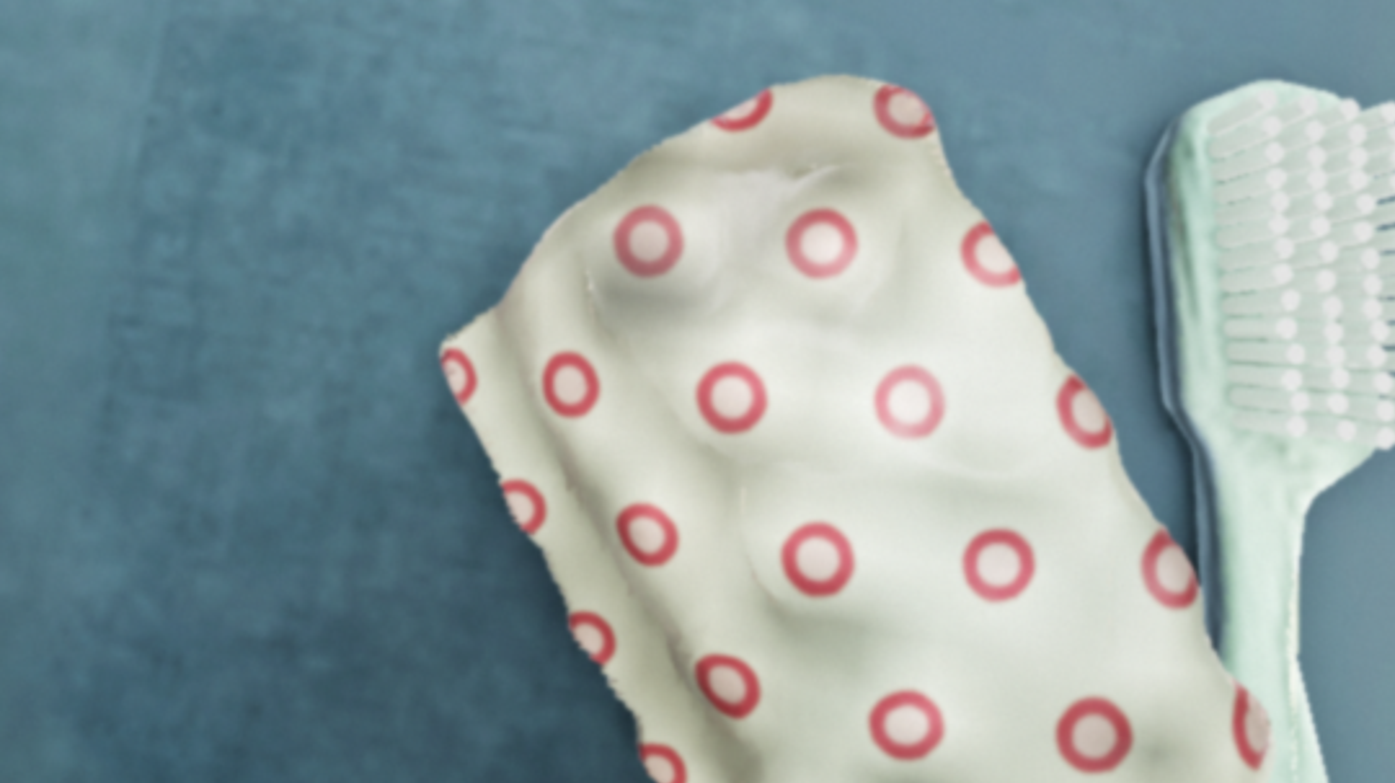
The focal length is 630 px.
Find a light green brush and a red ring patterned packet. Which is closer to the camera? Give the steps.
Light green brush: at (1225, 306), depth: about 12.0 cm
Red ring patterned packet: at (804, 396), depth: about 9.4 cm
Depths: 9.4 < 12.0
Closer to the camera: red ring patterned packet
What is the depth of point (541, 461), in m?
0.114
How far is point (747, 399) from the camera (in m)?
0.095
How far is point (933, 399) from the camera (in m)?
0.094
